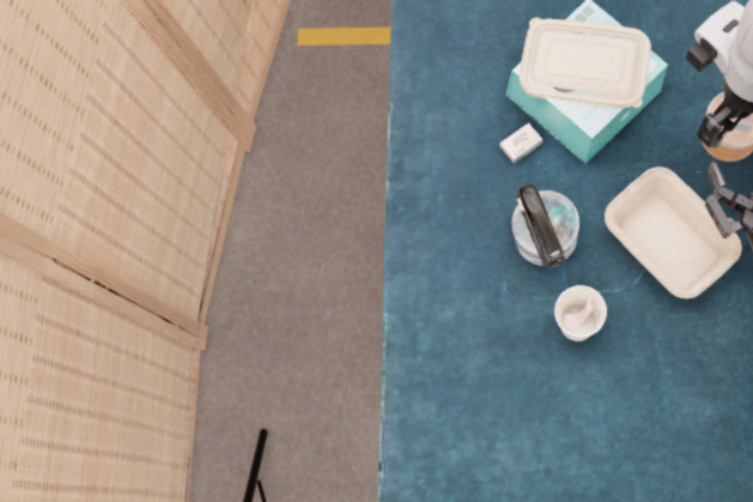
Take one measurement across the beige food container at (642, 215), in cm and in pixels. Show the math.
Actual size ≈ 18.9 cm
Edge pixels: (627, 185), (717, 279)
Size in pixels = √((717 - 627)² + (279 - 185)²) = 130 px
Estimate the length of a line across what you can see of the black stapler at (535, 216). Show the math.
Actual size ≈ 12.1 cm
Edge pixels: (523, 185), (555, 265)
Size in pixels = √((555 - 523)² + (265 - 185)²) = 86 px
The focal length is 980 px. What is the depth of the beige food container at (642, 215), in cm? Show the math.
Depth = focal length · actual size / size in pixels = 980 · 18.9 / 130 = 142.5 cm
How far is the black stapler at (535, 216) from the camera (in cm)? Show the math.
Depth = focal length · actual size / size in pixels = 980 · 12.1 / 86 = 137.9 cm
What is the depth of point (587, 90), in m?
1.448
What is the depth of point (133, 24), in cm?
174.0
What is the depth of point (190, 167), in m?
2.064
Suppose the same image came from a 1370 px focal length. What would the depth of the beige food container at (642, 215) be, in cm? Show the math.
Depth = focal length · actual size / size in pixels = 1370 · 18.9 / 130 = 199.2 cm
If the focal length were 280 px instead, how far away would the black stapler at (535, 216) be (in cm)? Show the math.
Depth = focal length · actual size / size in pixels = 280 · 12.1 / 86 = 39.4 cm
